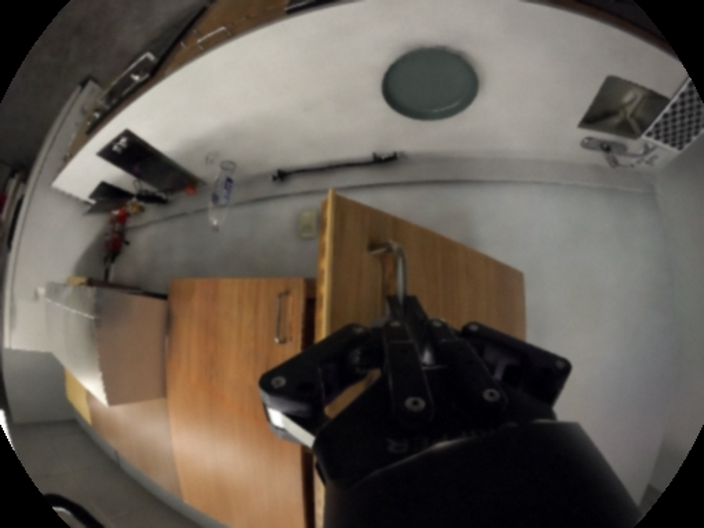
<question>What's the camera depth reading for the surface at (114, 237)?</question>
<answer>Around 1175 mm.</answer>
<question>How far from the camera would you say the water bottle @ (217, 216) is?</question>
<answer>It's roughly 879 mm from the lens.</answer>
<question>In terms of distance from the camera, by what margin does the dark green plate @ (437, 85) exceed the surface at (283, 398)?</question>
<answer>I'd say 483 mm.</answer>
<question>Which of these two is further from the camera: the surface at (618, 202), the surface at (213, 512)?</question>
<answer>Looks like the surface at (618, 202).</answer>
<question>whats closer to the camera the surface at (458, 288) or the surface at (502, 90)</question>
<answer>That's the surface at (458, 288).</answer>
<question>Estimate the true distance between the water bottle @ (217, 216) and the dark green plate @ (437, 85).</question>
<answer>roughly 833 mm</answer>
